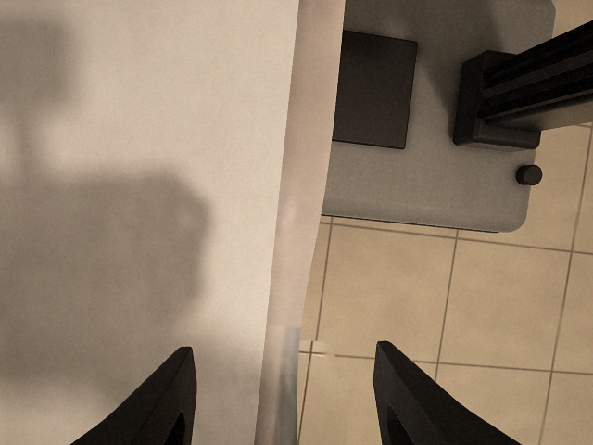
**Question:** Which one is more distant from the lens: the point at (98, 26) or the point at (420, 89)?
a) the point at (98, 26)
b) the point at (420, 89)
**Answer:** b) the point at (420, 89)

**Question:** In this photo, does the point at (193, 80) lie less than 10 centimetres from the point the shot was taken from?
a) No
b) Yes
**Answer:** a) No

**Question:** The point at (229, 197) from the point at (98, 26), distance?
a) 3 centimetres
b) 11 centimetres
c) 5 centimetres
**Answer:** b) 11 centimetres

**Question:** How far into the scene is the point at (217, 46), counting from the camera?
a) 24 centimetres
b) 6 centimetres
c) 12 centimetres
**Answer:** a) 24 centimetres

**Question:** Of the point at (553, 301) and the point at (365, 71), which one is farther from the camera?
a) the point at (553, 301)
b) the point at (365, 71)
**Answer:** a) the point at (553, 301)

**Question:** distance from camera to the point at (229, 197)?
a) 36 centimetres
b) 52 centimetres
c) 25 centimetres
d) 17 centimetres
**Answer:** c) 25 centimetres

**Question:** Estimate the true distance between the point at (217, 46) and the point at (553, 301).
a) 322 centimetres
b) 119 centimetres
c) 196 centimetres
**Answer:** b) 119 centimetres

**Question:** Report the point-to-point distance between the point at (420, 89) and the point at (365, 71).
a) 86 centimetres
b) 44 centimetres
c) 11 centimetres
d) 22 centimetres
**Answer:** c) 11 centimetres

